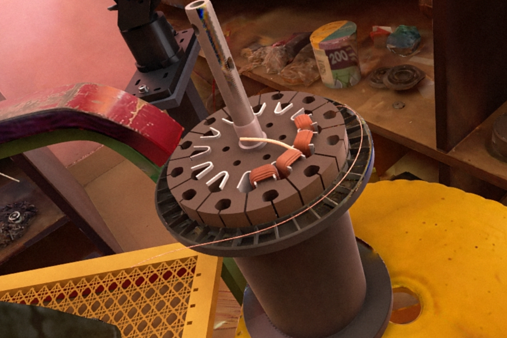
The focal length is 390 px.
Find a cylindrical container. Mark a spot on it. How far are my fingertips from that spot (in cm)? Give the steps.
Where the fingertips would meet: at (311, 316), depth ≈ 8.6 cm
Cylindrical container: at (344, 73), depth ≈ 73.0 cm
Ahead = object depth − fingertip depth = 73.0 − 8.6 = 64.4 cm
Right of the fingertips ≈ 8.6 cm
Down from the fingertips ≈ -20.2 cm
Distance = √(ahead² + right² + down²) = √(64.4² + 8.6² + (-20.2)²) = 68.0 cm
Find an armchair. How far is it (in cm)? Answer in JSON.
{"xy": [114, 265], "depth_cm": 46.8}
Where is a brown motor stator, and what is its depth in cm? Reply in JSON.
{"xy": [270, 158], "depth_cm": 25.8}
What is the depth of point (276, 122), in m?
0.288
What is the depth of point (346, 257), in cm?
31.6
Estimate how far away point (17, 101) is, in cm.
38.5
